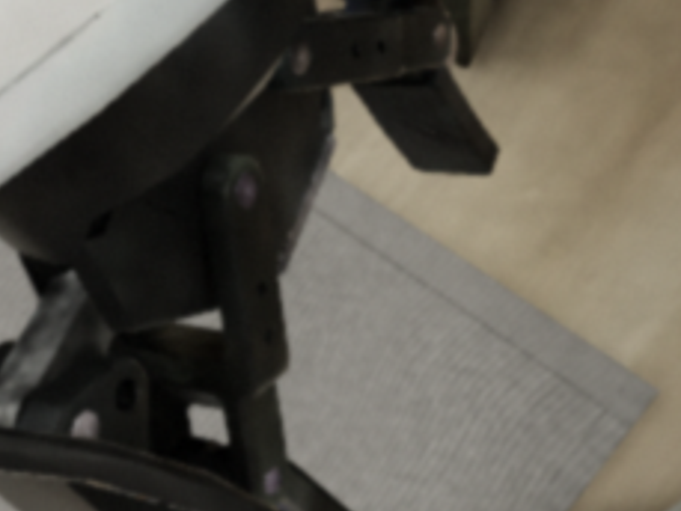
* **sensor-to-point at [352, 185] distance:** 0.495 m.
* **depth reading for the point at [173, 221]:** 0.227 m.
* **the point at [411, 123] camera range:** 0.312 m.
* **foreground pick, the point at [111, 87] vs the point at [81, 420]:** The point at [111, 87].
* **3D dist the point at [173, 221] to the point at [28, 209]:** 0.030 m.
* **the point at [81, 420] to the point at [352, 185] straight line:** 0.296 m.
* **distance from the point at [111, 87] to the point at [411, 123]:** 0.194 m.
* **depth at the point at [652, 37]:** 0.503 m.
